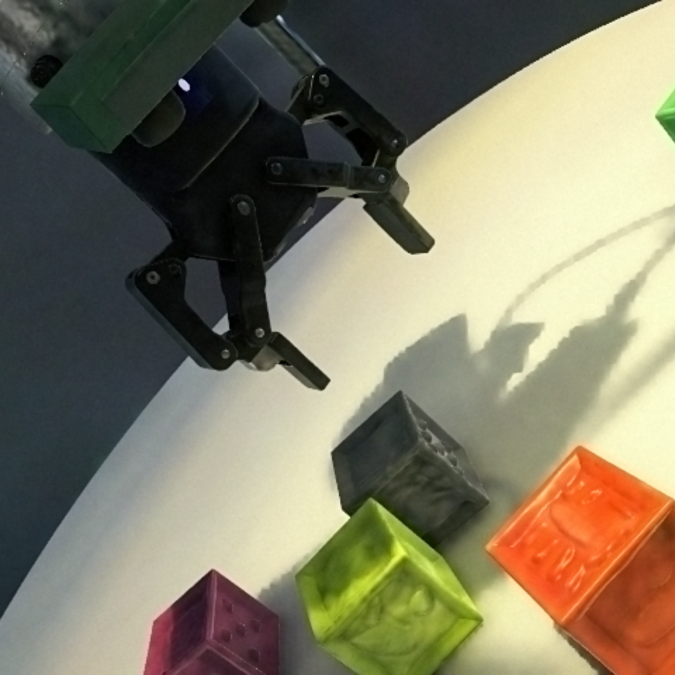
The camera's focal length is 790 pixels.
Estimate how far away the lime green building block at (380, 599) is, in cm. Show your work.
Actual size ≈ 7.4 cm
Edge pixels: (323, 545), (443, 660)
Size in pixels = √((443 - 323)² + (660 - 545)²) = 166 px
Distance from the camera = focal length · actual size / size in pixels = 790 · 7.4 / 166 = 35.2 cm
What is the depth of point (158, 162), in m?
0.330
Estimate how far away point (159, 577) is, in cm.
64.2
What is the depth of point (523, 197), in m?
0.616
